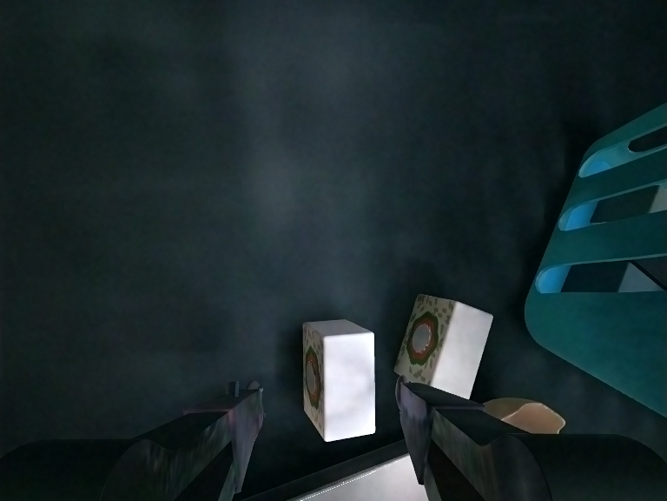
What's the depth to the white rectangular block near (346,410)? Reply in plain English.
I'd say 13.9 cm.
Pick the nearer of the teal basket near (571,325) and the spot at pixel (121,497). Reply in plain English.
The spot at pixel (121,497) is in front.
Work out how far the spot at pixel (5,457) is from the camera's viewpoint. Reply in plain English.
About 6.1 cm.
Between the spot at pixel (538,377) and the spot at pixel (188,93), which is nearer the lens? Reply in plain English.
The spot at pixel (188,93), I think.
Depth to the spot at pixel (97,441), please. Reply in plain English.
Close to 6.4 cm.
